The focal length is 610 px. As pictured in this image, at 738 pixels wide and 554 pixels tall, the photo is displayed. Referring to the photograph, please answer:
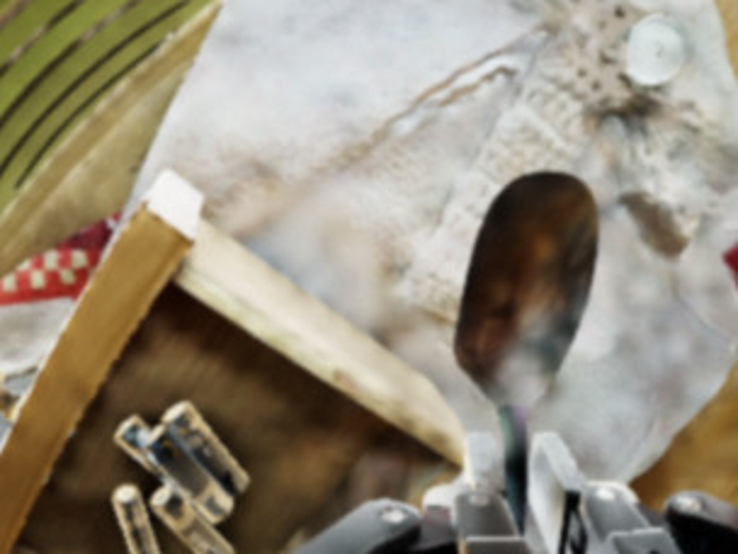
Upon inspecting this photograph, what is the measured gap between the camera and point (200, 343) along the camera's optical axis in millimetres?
240

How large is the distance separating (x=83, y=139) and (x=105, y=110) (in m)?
0.014

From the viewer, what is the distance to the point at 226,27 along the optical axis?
0.221 metres

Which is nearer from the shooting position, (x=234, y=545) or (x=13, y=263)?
(x=13, y=263)

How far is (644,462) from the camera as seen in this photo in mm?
319

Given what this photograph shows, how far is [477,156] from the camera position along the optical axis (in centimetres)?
24.8

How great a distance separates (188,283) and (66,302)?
3.70 inches

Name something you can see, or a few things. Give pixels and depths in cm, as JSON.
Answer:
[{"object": "battery", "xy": [200, 540], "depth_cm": 25.4}, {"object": "spoon", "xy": [525, 317], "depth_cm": 15.6}]

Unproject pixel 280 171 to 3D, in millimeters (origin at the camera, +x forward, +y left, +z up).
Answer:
(232, 34, 41)

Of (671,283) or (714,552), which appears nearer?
(714,552)

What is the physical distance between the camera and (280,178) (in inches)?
9.18

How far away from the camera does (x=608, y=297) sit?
281 mm

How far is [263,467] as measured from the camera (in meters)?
0.264

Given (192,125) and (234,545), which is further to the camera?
(234,545)

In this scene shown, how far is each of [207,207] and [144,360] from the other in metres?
0.067

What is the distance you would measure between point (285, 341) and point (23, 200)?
0.459ft

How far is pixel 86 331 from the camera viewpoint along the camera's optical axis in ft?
0.536

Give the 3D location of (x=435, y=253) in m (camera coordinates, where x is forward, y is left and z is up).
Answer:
(0.252, -0.027, 0.010)
